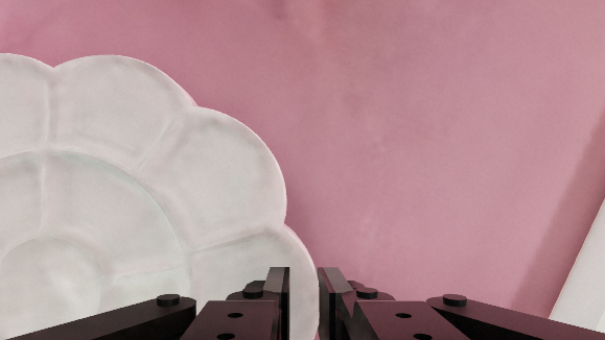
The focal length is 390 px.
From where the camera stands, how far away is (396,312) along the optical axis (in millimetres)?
64

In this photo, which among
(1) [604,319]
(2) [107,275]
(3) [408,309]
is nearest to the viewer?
(3) [408,309]

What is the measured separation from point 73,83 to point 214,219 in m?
0.068

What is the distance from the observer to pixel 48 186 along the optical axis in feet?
0.421

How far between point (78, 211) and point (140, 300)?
0.124 ft

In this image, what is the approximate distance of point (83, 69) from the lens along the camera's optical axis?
131 millimetres

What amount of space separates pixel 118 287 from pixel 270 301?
0.085m

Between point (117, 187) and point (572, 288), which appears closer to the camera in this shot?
point (117, 187)

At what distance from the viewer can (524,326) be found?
7.2 cm

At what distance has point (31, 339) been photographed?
2.50 inches

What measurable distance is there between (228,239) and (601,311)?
0.143m

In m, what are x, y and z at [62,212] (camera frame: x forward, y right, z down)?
(0.131, -0.083, 0.015)

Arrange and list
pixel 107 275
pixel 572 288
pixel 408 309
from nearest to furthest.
pixel 408 309 → pixel 107 275 → pixel 572 288

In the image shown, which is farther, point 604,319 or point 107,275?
point 604,319

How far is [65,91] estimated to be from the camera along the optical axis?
132mm

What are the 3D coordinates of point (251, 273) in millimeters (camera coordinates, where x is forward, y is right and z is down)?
(136, -18, 36)

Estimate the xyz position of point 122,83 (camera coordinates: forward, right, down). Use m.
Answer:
(0.135, -0.063, -0.030)

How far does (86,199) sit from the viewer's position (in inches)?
5.26

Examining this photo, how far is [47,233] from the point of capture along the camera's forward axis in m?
0.127

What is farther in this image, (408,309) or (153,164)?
(153,164)

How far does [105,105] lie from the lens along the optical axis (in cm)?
13.8

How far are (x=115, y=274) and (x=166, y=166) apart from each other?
40 millimetres

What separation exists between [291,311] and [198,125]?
0.233ft
